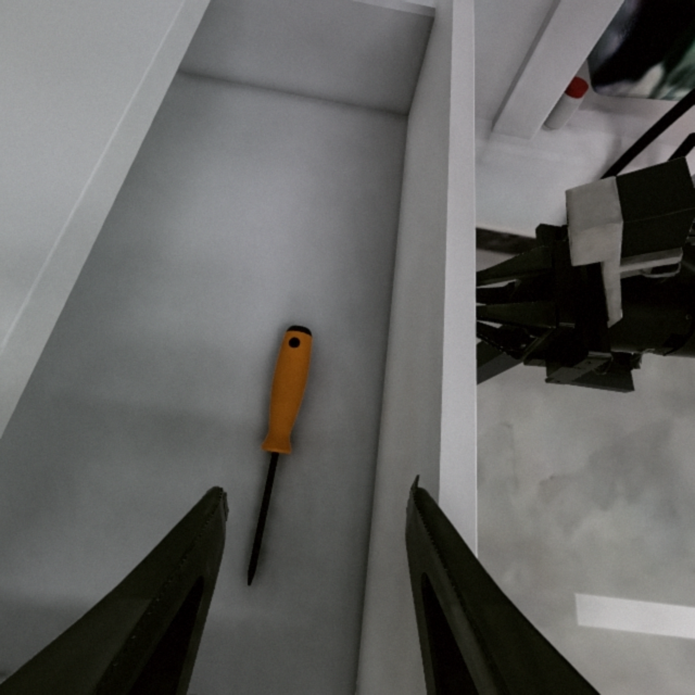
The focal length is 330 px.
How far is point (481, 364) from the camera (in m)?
0.622
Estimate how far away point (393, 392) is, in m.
0.231
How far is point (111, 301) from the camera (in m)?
0.277
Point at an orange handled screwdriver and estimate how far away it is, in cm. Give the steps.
Position in the image: (281, 421)
Edge pixels: (248, 585), (300, 325)
Span in the image = sqrt((300 - 248)^2 + (585 - 325)^2) = 265 px
Real span ≈ 17.6 cm
Distance from the camera = focal length * real span / span in the image = 330 * 17.6 / 265 = 21.9 cm
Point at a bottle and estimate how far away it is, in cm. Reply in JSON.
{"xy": [575, 100], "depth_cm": 67.8}
